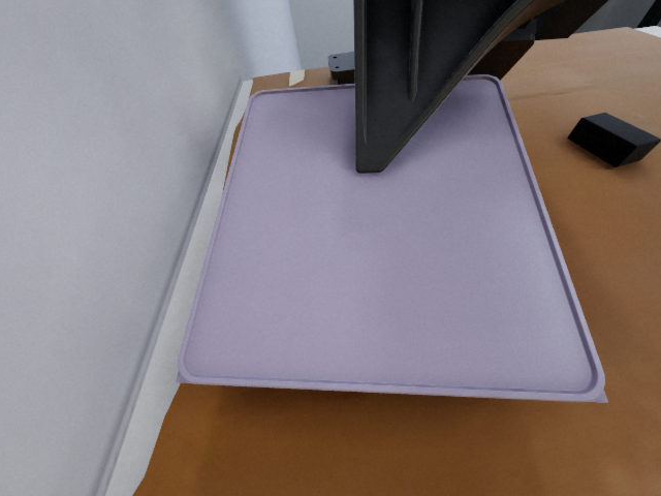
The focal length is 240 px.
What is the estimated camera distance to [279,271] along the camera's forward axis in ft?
0.317

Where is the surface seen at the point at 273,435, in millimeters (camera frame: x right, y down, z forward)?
(-27, 89, 114)

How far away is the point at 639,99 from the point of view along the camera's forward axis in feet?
0.771

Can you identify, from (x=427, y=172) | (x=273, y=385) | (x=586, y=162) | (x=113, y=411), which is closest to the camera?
(x=273, y=385)

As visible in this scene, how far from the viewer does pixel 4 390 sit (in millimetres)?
92

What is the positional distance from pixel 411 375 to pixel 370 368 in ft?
0.044

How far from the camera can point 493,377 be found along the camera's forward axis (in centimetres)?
7.2

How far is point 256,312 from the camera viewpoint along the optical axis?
9.2 cm

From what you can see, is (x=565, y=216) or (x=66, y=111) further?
(x=565, y=216)

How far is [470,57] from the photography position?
0.287 feet

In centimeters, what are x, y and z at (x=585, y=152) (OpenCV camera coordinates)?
(23.1, -8.6, 19.9)

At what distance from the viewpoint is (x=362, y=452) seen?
10.6 centimetres

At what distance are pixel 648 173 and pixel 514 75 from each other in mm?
209

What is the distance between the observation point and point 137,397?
5.55 inches

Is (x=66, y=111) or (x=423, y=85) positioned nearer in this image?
(x=423, y=85)

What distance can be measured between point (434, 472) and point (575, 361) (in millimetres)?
74

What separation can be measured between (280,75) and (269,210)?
0.384 meters
